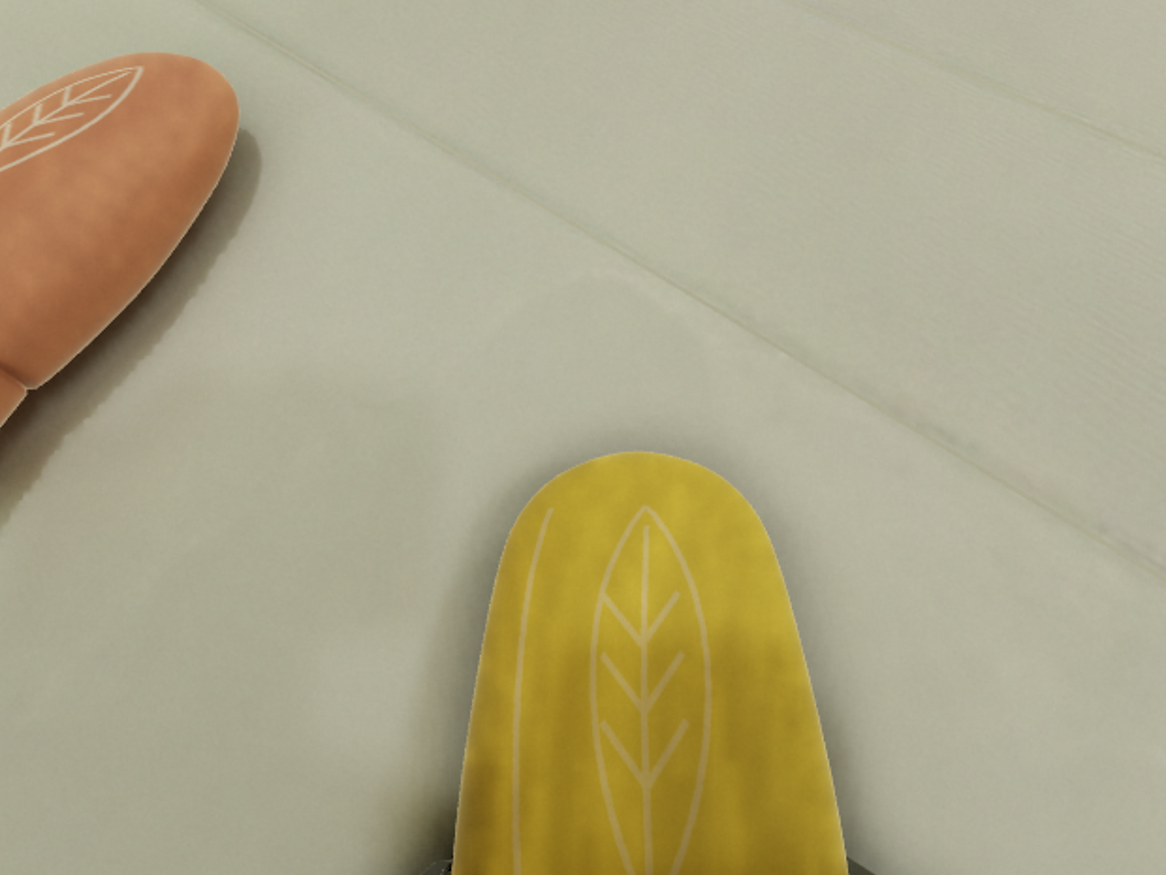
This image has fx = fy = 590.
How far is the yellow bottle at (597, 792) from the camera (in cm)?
6.6
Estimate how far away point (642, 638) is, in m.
0.069
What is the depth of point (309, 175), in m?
0.138
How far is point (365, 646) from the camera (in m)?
0.094
